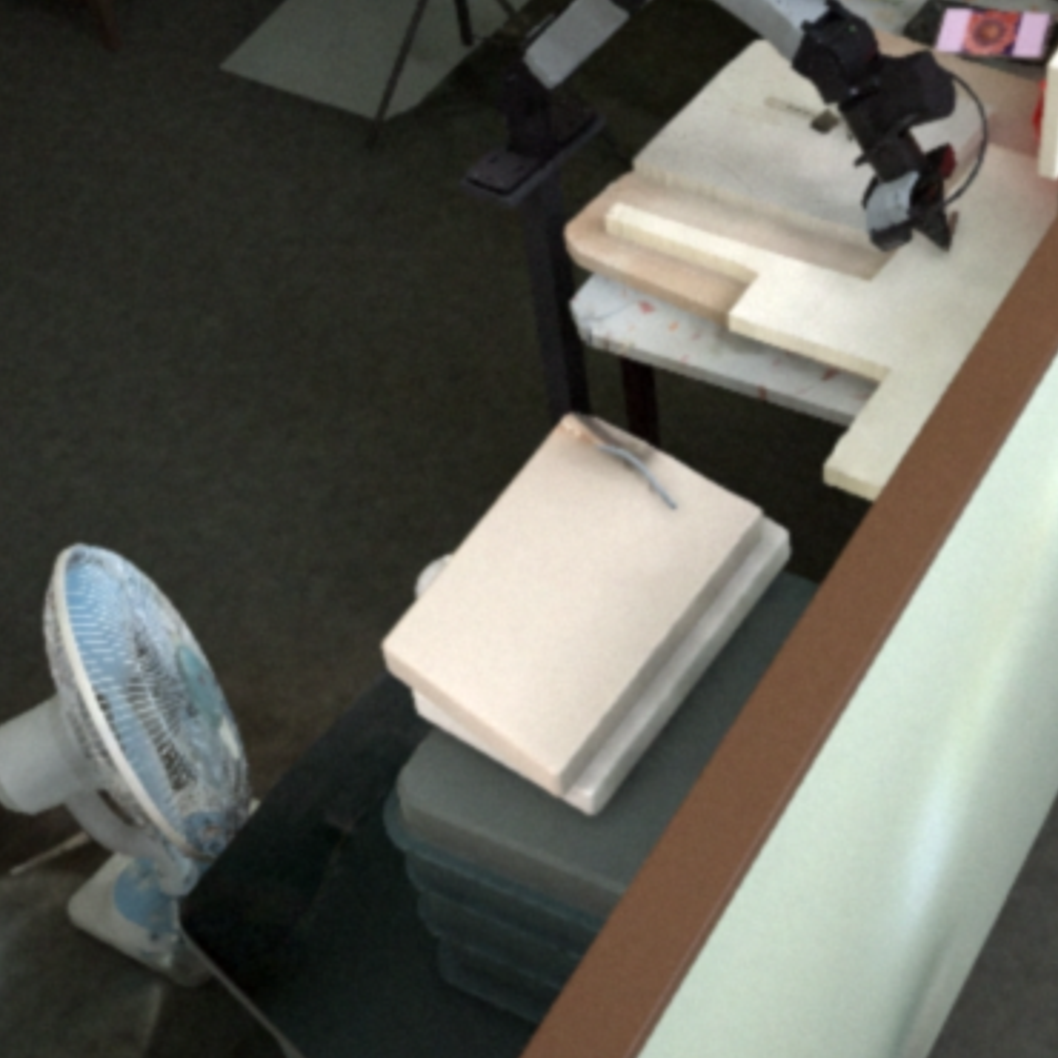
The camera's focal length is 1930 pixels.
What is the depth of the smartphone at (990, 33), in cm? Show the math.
Actual size ≈ 15.0 cm
Opposite edges: (935, 31), (1049, 37)
Size in pixels = √((1049 − 935)² + (37 − 31)²) = 114 px
Depth = focal length × actual size ÷ size in pixels = 1930 × 15.0 ÷ 114 = 253.9 cm
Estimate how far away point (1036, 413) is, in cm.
171.6
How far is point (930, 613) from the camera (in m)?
1.612
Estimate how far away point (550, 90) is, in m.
2.336
